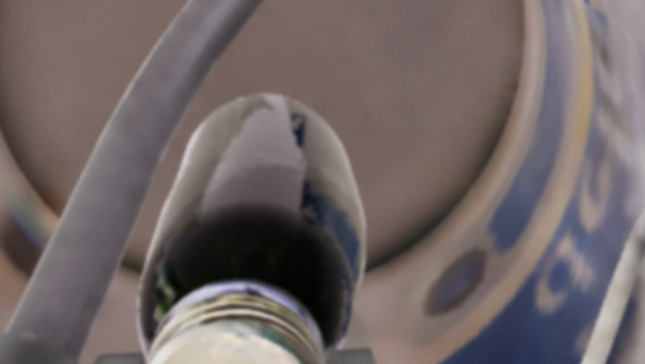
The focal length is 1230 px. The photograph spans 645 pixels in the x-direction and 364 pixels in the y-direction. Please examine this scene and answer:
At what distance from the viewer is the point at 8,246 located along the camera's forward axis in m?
0.372

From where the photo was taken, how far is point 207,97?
0.407m

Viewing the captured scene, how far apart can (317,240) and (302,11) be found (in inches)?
7.91

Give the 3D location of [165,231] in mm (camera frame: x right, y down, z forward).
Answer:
(-28, 9, 217)

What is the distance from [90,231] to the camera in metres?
0.049

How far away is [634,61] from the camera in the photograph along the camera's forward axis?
282 mm

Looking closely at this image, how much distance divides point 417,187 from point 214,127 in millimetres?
167

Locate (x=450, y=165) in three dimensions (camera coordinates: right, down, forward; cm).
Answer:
(4.3, -0.6, 41.7)

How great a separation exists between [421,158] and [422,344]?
0.254 ft

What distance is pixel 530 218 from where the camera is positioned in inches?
14.14

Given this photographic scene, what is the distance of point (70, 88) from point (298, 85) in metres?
0.076

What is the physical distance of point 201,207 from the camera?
21.4 centimetres

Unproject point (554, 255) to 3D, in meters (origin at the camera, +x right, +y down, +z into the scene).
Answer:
(0.062, 0.020, 0.333)

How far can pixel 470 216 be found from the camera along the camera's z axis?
0.406 meters

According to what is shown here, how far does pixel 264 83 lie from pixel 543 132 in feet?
0.310

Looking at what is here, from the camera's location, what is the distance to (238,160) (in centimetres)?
23.3

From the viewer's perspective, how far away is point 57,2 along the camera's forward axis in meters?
0.396
